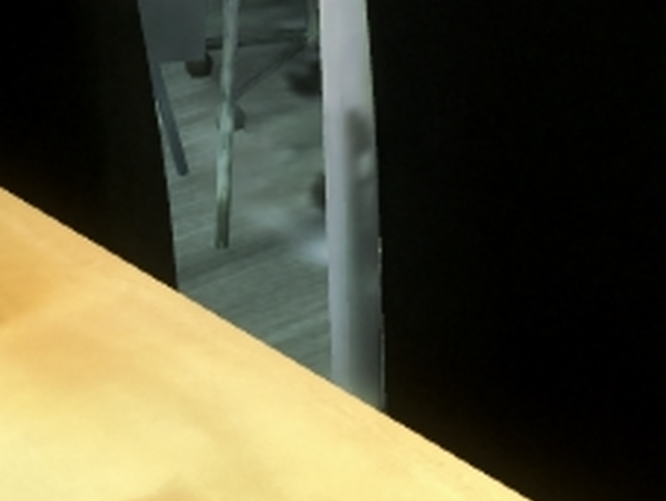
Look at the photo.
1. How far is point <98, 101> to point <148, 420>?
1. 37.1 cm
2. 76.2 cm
1
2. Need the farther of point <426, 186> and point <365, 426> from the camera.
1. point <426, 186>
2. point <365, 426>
1
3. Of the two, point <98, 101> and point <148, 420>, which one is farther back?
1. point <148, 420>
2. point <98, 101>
2
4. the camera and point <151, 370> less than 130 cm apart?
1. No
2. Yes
2
